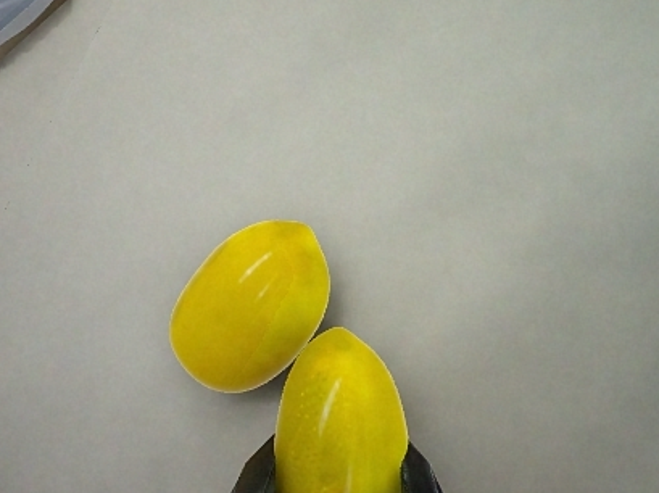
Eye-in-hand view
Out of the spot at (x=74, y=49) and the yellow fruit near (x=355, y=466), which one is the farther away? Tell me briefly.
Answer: The farther one is the spot at (x=74, y=49).
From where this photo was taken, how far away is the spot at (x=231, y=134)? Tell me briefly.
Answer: Its depth is about 20.9 cm.
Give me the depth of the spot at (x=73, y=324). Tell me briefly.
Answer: 19.3 cm from the camera.
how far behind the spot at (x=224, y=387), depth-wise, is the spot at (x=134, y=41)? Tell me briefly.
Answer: Depth difference is 11.7 cm.
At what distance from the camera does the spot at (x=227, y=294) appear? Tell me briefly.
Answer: Roughly 12.1 cm.
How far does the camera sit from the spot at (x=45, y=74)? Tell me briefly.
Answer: About 26.1 cm.
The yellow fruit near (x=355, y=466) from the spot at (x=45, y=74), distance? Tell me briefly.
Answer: About 32.5 cm, straight-line.
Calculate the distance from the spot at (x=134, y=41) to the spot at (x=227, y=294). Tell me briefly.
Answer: Somewhere around 23.4 cm.
